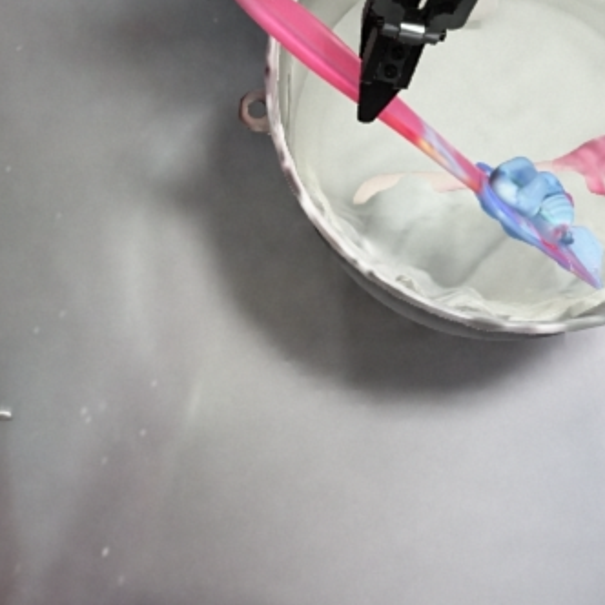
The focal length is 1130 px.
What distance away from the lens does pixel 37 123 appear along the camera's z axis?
0.734m

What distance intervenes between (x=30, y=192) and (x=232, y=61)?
157mm

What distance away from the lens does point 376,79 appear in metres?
0.463

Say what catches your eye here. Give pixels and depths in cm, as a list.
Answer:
- pink spatula (512, 199): 53.3 cm

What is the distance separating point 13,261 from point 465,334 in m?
0.300

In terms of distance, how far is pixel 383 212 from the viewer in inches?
25.82

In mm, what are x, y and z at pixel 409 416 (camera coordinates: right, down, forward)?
(65, 69, 693)

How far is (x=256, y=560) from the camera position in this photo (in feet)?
2.233

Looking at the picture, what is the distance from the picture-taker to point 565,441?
688mm

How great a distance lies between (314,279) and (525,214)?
199 mm

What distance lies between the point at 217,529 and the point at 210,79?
287mm

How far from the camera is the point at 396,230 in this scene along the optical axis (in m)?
0.653

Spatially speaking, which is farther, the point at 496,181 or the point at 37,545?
the point at 37,545

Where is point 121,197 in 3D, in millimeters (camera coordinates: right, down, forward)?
(-116, -67, 723)

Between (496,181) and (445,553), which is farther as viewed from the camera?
(445,553)

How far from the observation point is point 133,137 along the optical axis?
0.730 metres

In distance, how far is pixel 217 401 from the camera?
0.698m

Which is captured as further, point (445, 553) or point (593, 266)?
point (445, 553)
